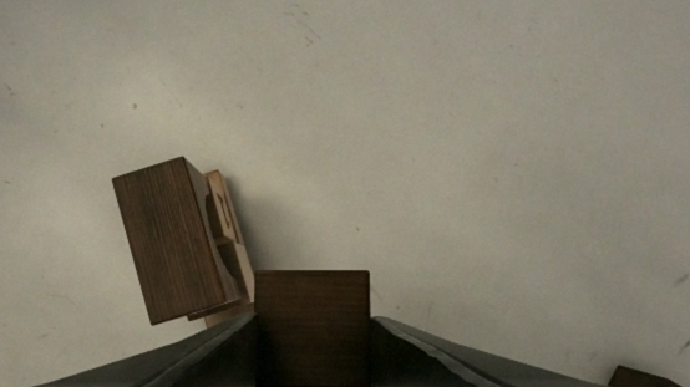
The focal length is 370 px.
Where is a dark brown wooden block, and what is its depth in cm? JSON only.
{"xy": [171, 271], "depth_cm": 14.2}
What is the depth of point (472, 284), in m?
0.21
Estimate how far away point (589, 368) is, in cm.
20.9
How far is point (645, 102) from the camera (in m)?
0.22
